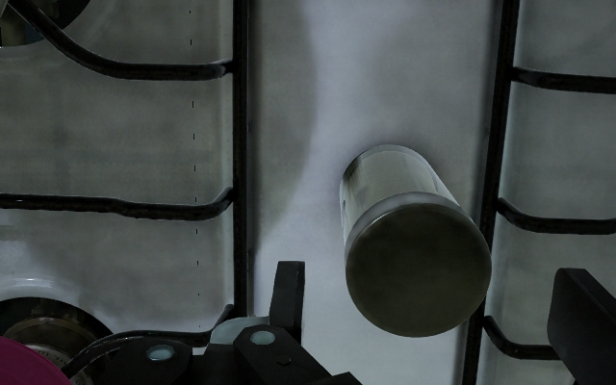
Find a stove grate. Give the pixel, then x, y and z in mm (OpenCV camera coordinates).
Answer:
(541,223), at (94, 13, 247)

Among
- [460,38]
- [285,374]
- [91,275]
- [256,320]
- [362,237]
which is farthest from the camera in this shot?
[91,275]

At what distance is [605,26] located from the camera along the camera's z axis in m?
0.276

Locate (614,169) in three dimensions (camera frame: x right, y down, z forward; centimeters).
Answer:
(14.7, -1.1, 29.4)

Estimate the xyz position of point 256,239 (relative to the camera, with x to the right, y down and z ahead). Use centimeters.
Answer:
(-2.4, 2.2, 28.3)

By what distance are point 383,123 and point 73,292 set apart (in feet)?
0.592

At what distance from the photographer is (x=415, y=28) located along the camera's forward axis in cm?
25.4

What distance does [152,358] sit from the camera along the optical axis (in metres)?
0.110

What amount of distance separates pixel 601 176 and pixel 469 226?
0.149 metres

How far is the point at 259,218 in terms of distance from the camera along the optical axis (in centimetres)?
27.9

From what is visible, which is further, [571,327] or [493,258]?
[493,258]

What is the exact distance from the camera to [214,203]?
10.02 inches

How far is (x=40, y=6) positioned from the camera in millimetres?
292

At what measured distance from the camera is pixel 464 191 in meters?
0.273

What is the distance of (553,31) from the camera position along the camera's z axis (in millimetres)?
277

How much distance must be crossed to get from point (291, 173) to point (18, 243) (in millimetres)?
149

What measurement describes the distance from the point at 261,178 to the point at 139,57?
0.081 m

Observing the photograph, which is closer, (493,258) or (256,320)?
(256,320)
